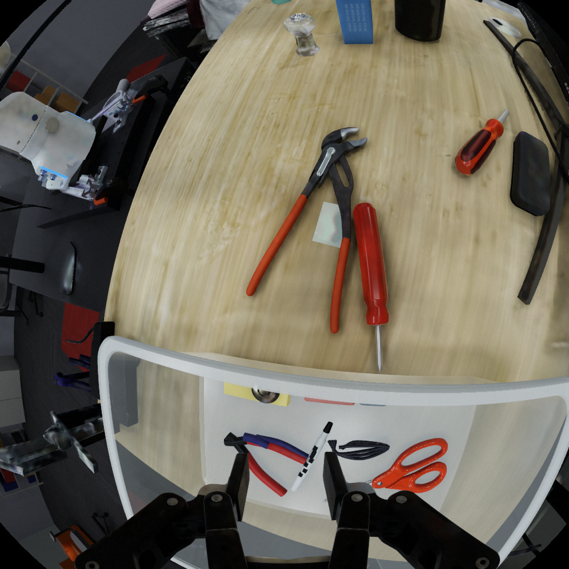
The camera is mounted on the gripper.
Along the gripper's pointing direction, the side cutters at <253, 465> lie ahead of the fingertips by 138 millimetres.
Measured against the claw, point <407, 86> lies right.
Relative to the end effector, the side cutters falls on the left.
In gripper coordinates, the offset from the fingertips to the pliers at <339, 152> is 62 millimetres to the right, 261 millimetres up and 134 millimetres forward.
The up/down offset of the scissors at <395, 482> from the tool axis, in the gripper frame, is 124 millimetres down.
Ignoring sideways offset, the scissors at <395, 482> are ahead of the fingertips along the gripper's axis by 95 millimetres.
